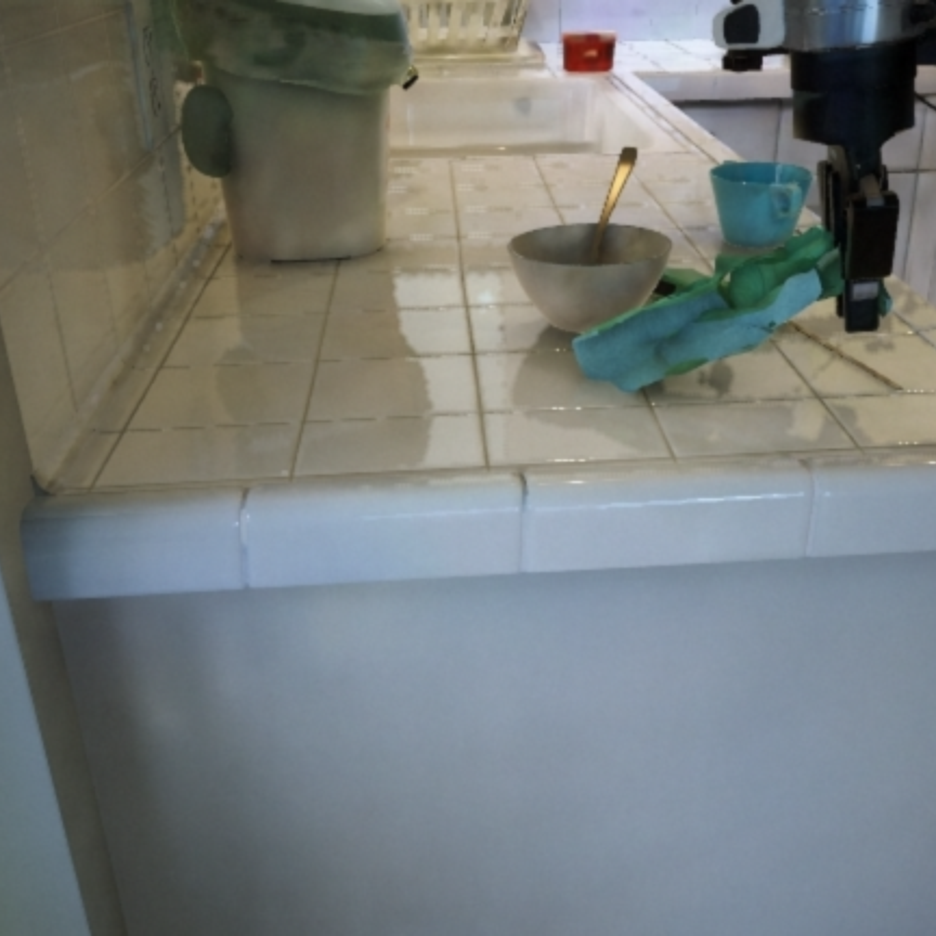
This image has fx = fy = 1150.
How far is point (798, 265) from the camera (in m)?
0.780
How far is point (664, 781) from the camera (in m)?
0.755
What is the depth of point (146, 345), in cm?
86.3
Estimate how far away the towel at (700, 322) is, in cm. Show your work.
Actual size ~ 18.0 cm
Edges: (600, 381), (833, 244)
Size in the image = sqrt((833 - 600)**2 + (381 - 244)**2) = 270 px
Distance from the camera = focal length * actual size / size in the image = 1150 * 18.0 / 270 = 76.7 cm
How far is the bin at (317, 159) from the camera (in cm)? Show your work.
Actual size ~ 18.3 cm
Edges: (179, 132), (390, 132)
Size in the image = 390 - 179 = 211 px
Distance from the camera = focal length * actual size / size in the image = 1150 * 18.3 / 211 = 99.7 cm
